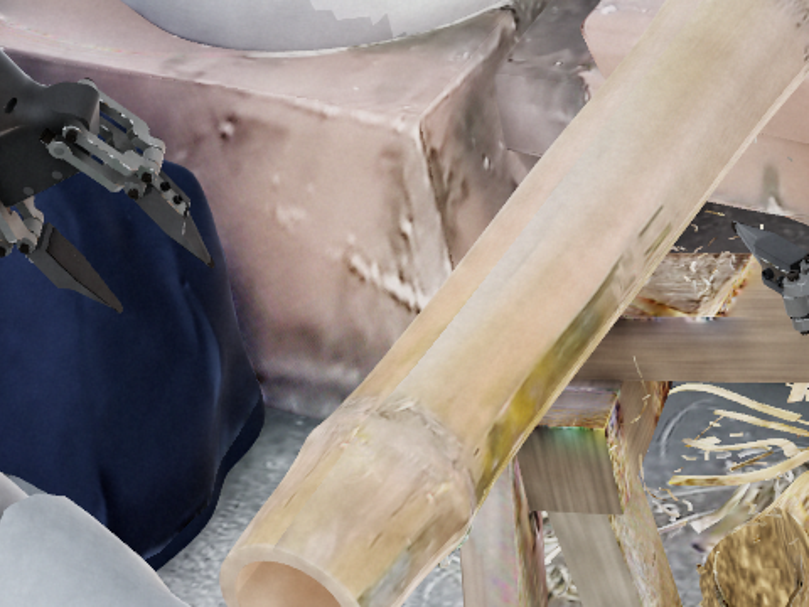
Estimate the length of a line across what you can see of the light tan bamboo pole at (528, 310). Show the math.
True size ≈ 7.7 cm
Endpoints: (460, 261), (589, 355)
Size in the image = √((589 - 460)² + (355 - 261)²) = 160 px
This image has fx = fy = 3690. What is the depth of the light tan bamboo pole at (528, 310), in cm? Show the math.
Distance from the camera = focal length × true size / size in the image = 3690 × 7.7 / 160 = 177.6 cm
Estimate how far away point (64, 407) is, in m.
2.399
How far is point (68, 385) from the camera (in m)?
2.388
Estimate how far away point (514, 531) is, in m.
1.907
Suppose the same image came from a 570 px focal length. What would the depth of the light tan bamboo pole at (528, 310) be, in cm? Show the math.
Distance from the camera = focal length × true size / size in the image = 570 × 7.7 / 160 = 27.4 cm
